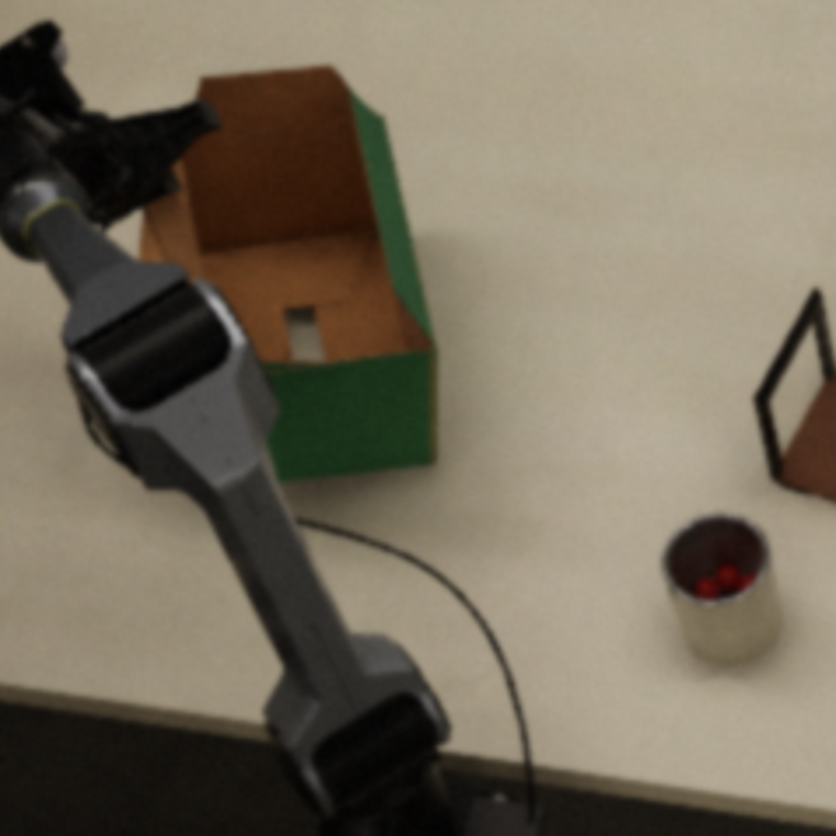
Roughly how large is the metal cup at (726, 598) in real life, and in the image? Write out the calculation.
Actual span ≈ 10.2 cm
Endpoints: (703, 514), (744, 663)
Apparent span = √((744 - 703)² + (663 - 514)²) = 155 px
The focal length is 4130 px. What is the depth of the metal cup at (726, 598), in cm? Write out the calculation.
Depth = focal length · actual span / apparent span = 4130 · 10.2 / 155 = 271.8 cm
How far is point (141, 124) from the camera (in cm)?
268.0
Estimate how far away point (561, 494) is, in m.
2.80
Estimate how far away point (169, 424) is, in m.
2.34
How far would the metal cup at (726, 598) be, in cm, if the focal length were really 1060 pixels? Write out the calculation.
Depth = focal length · actual span / apparent span = 1060 · 10.2 / 155 = 69.8 cm
